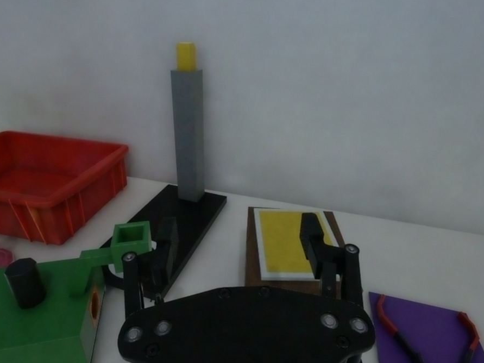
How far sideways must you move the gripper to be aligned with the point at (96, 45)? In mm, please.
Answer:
200 mm left
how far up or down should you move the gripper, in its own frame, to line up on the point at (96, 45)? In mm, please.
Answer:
53 mm up
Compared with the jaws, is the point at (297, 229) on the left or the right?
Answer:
Right
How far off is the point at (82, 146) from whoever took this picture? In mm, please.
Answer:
Approx. 505 mm
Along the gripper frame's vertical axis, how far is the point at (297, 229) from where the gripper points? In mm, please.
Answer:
94 mm down
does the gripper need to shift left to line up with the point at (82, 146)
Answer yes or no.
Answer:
Yes
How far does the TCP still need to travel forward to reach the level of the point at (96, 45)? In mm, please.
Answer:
Approx. 358 mm
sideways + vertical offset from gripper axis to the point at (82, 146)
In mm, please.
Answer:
248 mm left, then 102 mm down
